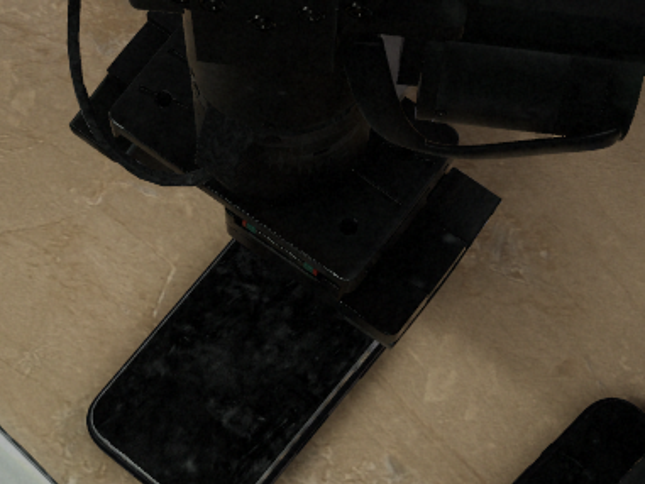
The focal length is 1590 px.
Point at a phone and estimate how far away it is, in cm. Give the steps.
Position in the image: (214, 442)
Endpoints: (160, 325), (297, 439)
Size in the image = sqrt((297 - 160)^2 + (439 - 325)^2) = 178 px
Real size ≈ 7.2 cm
Depth = focal length * real size / size in the image = 1590 * 7.2 / 178 = 64.3 cm
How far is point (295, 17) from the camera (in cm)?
37.7
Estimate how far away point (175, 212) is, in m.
0.666
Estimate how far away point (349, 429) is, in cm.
63.2
